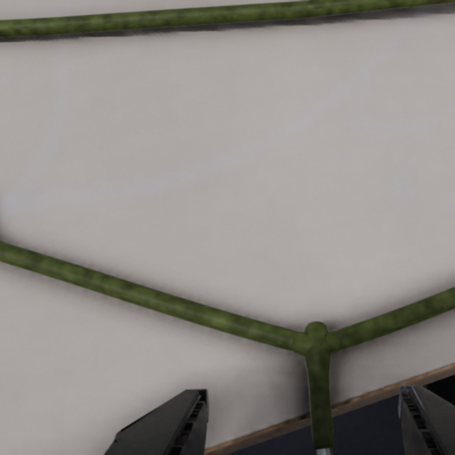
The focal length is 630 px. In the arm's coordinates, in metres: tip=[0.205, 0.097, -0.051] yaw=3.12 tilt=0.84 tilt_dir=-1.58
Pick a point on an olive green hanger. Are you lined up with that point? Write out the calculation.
Olive green hanger: at (312, 349)
Spot straight below the gripper: (305, 417)
Gap right in the picture ≈ 0.001 m
Gap up in the picture ≈ 0.011 m
Picture right, in the arm's axes = (cos(yaw), sin(yaw)) = (cos(3.12), sin(3.12)) = (-1.000, 0.022)
Picture up, in the arm's axes = (-sin(yaw), cos(yaw)) = (-0.022, -1.000)
Move = gap right · picture right + gap up · picture up = 0.001 · (-1.000, 0.022) + 0.011 · (-0.022, -1.000) = (-0.001, -0.011) m
Goal = tip + move = (0.205, 0.097) + (-0.001, -0.011) = (0.204, 0.086) m
Distance to move = √((-0.001)² + (-0.011)²) = 0.011 m
Lined up (within 0.02 m)? 0.011 < 0.02, so yes
